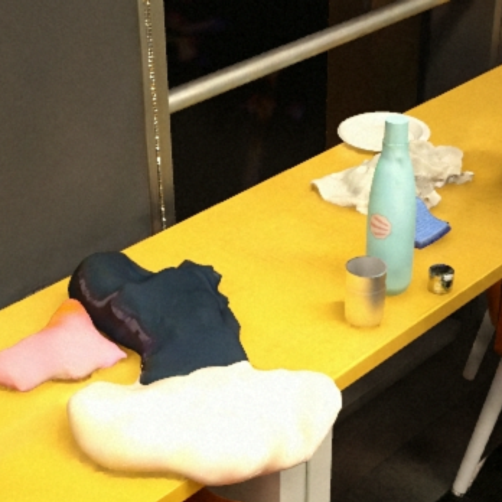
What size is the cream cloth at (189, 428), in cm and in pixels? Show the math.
True size: about 33.0 cm
Endpoints: (78, 444), (341, 407)
Size in pixels = sqrt((341 - 78)^2 + (444 - 407)^2) = 266 px
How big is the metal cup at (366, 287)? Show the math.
True size: about 9.9 cm
Endpoints: (366, 255), (366, 327)
Size in pixels = 327 - 255 = 72 px
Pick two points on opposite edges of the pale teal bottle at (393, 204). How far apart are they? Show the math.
True size: about 6.6 cm
Endpoints: (368, 203), (416, 206)
Size in pixels = sqrt((416 - 368)^2 + (206 - 203)^2) = 48 px
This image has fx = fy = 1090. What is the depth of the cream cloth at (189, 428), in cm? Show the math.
Depth = focal length * true size / size in pixels = 1090 * 33.0 / 266 = 135.2 cm
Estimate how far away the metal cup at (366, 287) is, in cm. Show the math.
Depth = focal length * true size / size in pixels = 1090 * 9.9 / 72 = 149.9 cm
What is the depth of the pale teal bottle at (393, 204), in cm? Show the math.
Depth = focal length * true size / size in pixels = 1090 * 6.6 / 48 = 149.9 cm
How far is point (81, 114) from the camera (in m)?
1.613
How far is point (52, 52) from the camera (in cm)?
153.5
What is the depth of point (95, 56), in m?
1.594
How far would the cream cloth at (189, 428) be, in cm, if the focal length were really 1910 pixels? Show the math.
Depth = focal length * true size / size in pixels = 1910 * 33.0 / 266 = 237.0 cm
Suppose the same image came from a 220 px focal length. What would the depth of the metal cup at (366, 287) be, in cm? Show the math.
Depth = focal length * true size / size in pixels = 220 * 9.9 / 72 = 30.2 cm
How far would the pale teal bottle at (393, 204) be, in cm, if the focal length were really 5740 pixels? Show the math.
Depth = focal length * true size / size in pixels = 5740 * 6.6 / 48 = 789.2 cm
